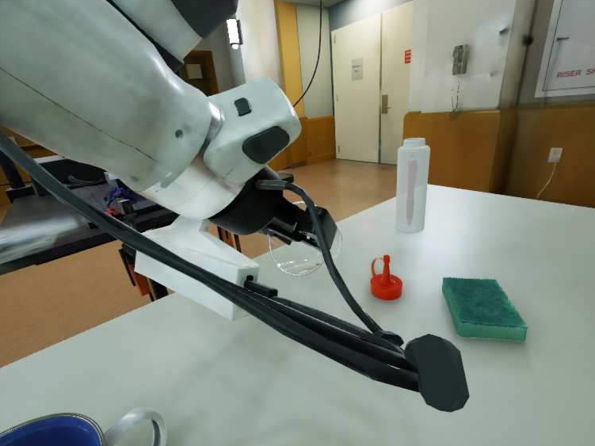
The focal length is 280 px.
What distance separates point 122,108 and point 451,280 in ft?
1.223

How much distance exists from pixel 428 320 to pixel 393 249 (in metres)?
0.169

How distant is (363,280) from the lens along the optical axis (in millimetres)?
403

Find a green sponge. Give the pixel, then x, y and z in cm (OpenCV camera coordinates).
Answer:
[483,299], at (20.9, 8.6, 31.3)

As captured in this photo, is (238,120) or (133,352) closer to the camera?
(238,120)

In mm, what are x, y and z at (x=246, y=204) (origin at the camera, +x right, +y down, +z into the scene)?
(-42, -15, 232)

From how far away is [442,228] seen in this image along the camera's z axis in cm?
53.0

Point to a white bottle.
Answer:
(409, 210)

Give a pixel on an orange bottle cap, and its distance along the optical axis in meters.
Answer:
(383, 281), 0.366 meters

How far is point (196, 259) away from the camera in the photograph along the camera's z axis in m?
0.204

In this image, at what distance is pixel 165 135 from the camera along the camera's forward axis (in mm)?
166

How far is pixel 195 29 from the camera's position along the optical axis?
0.674 ft

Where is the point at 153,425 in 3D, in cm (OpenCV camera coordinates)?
(-10.2, 14.3, 20.0)

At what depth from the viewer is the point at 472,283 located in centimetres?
34.0

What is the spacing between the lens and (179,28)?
19.9 centimetres

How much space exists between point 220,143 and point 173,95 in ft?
0.124

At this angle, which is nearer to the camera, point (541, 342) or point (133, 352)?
point (541, 342)

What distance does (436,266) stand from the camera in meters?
0.417

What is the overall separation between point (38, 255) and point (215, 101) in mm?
433

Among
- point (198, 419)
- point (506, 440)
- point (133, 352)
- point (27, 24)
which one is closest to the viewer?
point (27, 24)
